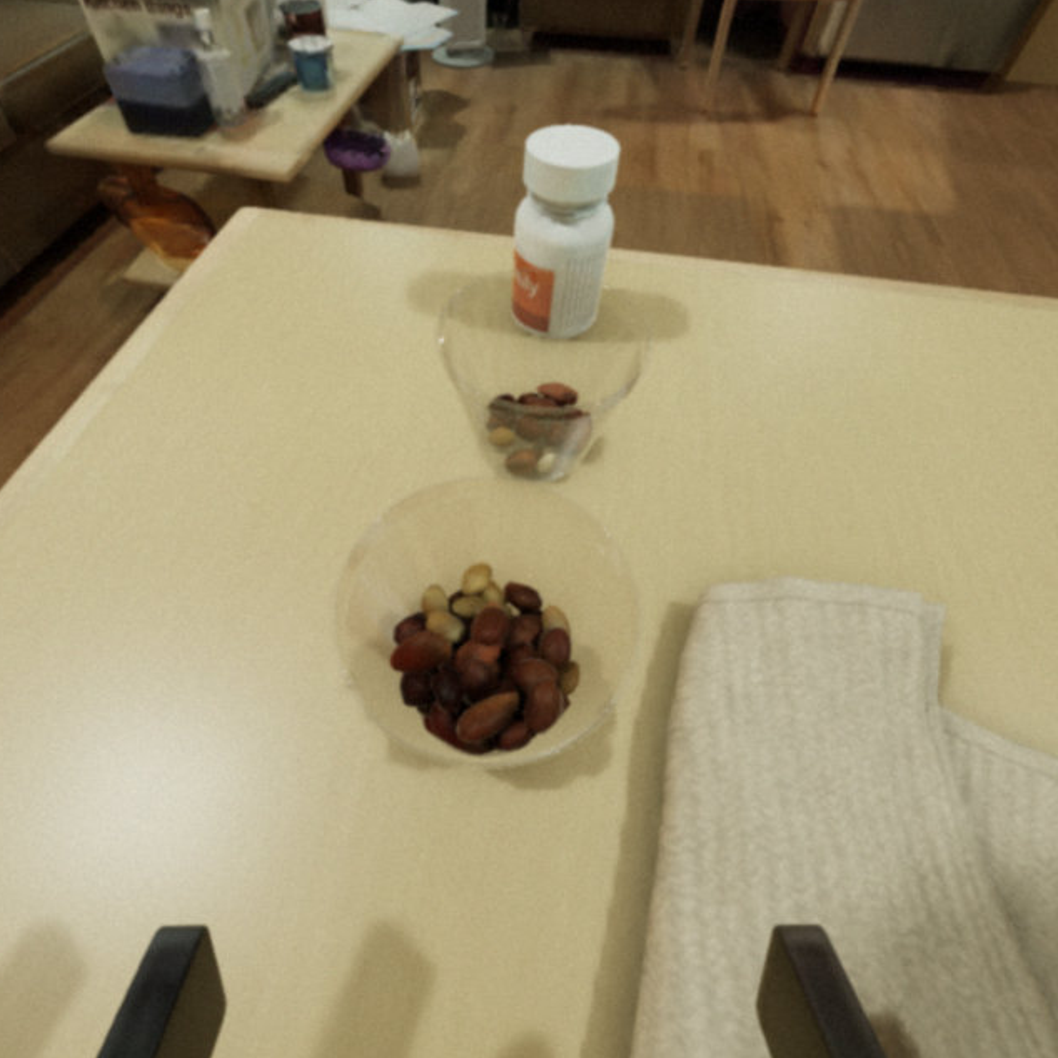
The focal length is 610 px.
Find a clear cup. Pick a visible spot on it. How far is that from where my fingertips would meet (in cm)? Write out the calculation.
Where the fingertips would meet: at (491, 880), depth ≈ 10.9 cm
Clear cup: at (603, 351), depth ≈ 27.9 cm
Ahead = object depth − fingertip depth = 27.9 − 10.9 = 17.0 cm
Right of the fingertips ≈ 5.3 cm
Down from the fingertips ≈ -12.5 cm
Distance = √(ahead² + right² + down²) = √(17.0² + 5.3² + (-12.5)²) = 21.8 cm
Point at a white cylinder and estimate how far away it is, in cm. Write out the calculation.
Pixel: (578, 164)
Opposite edges: (524, 158), (617, 168)
Span in pixels = √((617 − 524)² + (168 − 158)²) = 94 px
Actual span ≈ 4.3 cm
Distance = focal length × actual span ÷ span in pixels = 610 × 4.3 ÷ 94 = 27.9 cm
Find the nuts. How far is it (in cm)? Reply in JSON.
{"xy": [488, 621], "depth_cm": 19.9}
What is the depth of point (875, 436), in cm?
30.2
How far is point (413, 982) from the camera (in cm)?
17.3
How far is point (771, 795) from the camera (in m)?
0.178
